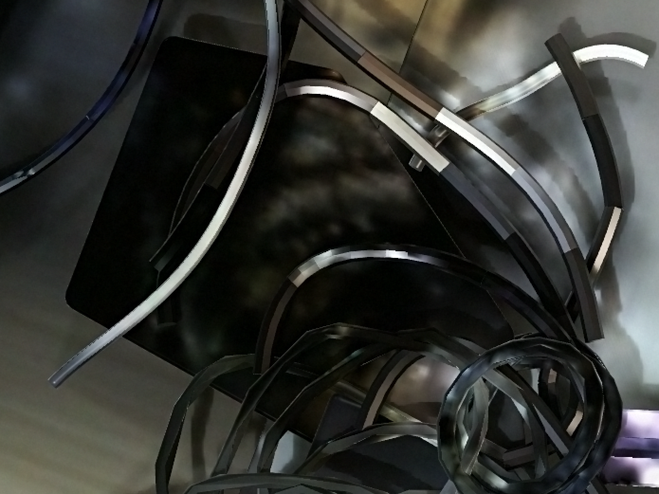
**Question:** Given 70 inches, is the spot at pixel (89,429) nearer the camera than that?
**Answer:** Yep

**Question:** Give the depth of the spot at pixel (40,297) relative to the camera. Use inches.
**Answer:** Roughly 32.9 inches from the viewpoint.

**Question:** Say the depth of the spot at pixel (9,475). Use inches.
**Answer:** Approximately 32.6 inches.

**Question:** The spot at pixel (144,287) — depth? Use inches.
**Answer:** It's 31.6 inches away.

**Question:** camera to the spot at pixel (31,28) distance pls
Use inches.
**Answer:** Around 33.6 inches.

**Question:** how far away is the spot at pixel (271,52) from the camera in this shot
Use inches.
**Answer:** 30.1 inches, roughly.

